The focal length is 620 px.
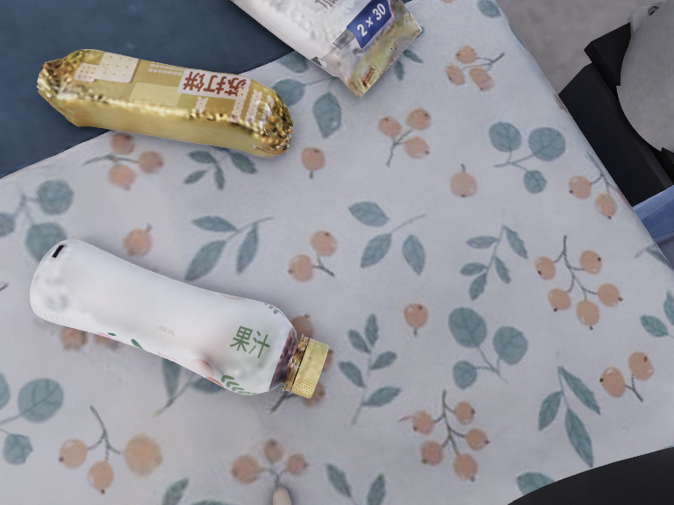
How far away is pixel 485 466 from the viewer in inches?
19.80

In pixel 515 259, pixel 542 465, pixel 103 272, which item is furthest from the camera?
pixel 515 259

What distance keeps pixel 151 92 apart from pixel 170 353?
206 millimetres

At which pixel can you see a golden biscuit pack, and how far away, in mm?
(147, 111), 489 mm

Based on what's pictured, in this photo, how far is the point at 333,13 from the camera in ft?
1.723

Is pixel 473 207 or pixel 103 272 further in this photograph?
pixel 473 207

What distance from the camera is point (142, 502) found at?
0.476 m

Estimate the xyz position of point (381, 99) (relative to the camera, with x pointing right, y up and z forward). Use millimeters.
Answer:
(41, 141, 568)

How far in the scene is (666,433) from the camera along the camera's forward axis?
52.3cm

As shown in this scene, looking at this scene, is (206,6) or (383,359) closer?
(383,359)

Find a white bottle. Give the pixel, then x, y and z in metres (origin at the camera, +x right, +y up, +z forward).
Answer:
(71, 296), at (-0.191, -0.032, 0.445)

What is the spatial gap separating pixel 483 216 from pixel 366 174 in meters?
0.112

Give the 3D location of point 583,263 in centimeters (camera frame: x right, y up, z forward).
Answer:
(21.9, -1.0, 54.9)

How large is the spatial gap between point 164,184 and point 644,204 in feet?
2.751

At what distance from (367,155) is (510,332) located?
0.199 meters

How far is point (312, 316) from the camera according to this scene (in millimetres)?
519

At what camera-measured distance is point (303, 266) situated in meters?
0.527

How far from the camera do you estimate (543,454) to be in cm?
51.1

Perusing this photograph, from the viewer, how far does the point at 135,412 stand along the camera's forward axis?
0.491 m
